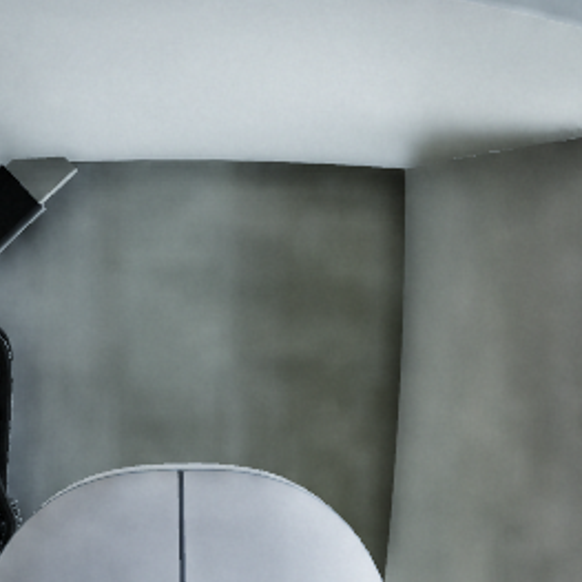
Which is at less depth: the spot at (321, 556) or the spot at (350, 268)?
Answer:
spot at (321, 556)
Which one's further back, the spot at (505, 499) or the spot at (65, 100)?
Answer:
spot at (505, 499)
The spot at (505, 499) and the spot at (549, 567): distance, in cm? Leave out the unit.
Answer:
2.0
5.7 centimetres — is the spot at (352, 94) closer than that to the camera?
Answer:
No
Calculate the distance from the spot at (350, 268) to the spot at (65, 100). Measure in cm. Leave out the unit.
Answer:
10.5
What depth would a depth sensor at the camera report for the spot at (549, 567), in cm? Leave out the unit.
Answer:
12.1
The spot at (191, 527) is how far from the camera, in cm? Leave out the unit.
Answer:
7.4
